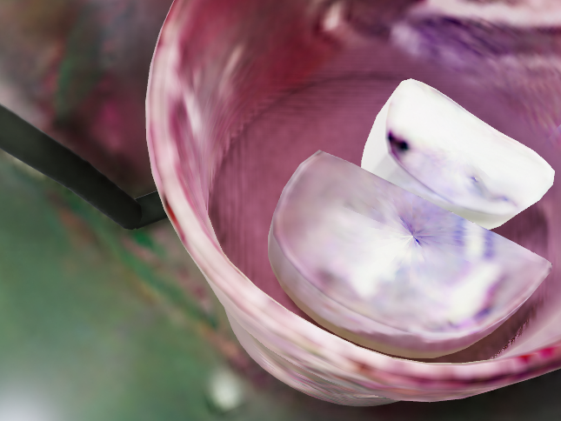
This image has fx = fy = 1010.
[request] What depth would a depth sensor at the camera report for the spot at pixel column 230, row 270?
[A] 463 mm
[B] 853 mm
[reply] A
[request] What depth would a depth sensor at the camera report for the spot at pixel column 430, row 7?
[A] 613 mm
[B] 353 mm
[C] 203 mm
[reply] A
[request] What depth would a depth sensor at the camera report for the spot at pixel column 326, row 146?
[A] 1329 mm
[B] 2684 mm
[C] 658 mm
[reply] C
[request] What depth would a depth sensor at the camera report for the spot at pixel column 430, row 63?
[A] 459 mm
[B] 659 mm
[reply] B
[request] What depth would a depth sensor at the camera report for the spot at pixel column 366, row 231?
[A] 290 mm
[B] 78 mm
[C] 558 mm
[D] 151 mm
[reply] C
